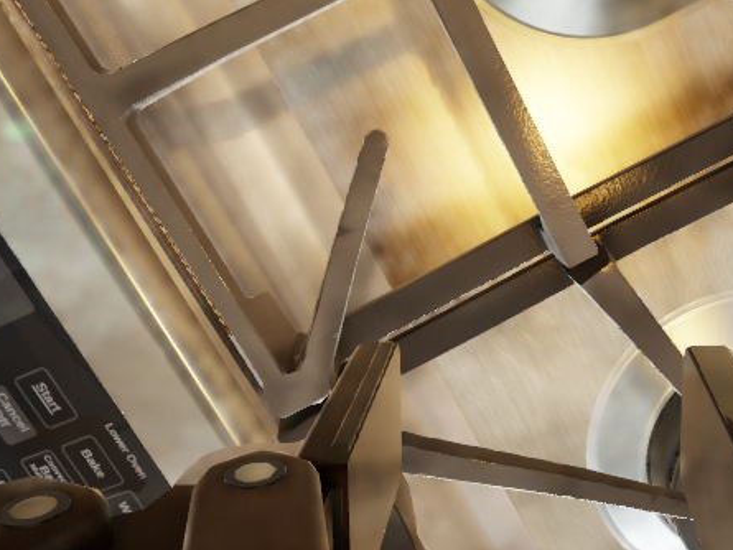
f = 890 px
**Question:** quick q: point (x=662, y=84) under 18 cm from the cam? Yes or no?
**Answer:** no

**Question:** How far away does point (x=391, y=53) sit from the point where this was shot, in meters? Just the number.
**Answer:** 0.324

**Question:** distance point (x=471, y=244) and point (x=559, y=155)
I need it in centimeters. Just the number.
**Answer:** 4.8

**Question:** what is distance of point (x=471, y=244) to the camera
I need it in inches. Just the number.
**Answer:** 13.5

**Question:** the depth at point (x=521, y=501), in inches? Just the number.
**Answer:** 14.7

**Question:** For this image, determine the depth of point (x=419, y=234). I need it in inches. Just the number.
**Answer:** 13.5

